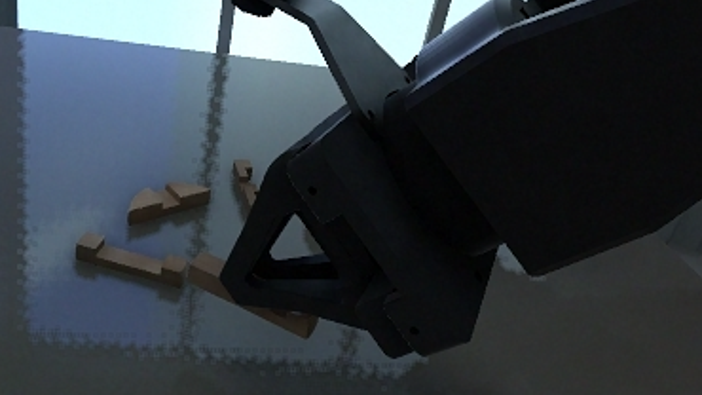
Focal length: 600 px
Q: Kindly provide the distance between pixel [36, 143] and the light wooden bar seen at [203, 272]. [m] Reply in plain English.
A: Looks like 0.208 meters.
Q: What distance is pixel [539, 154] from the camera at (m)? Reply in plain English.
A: About 0.151 meters from the camera.
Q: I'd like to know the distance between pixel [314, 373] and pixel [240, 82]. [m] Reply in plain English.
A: It comes to 0.341 meters.
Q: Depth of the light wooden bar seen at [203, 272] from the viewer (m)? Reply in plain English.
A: The camera is 0.253 meters from the light wooden bar seen at [203, 272].
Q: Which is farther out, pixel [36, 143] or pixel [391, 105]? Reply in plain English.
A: pixel [36, 143]
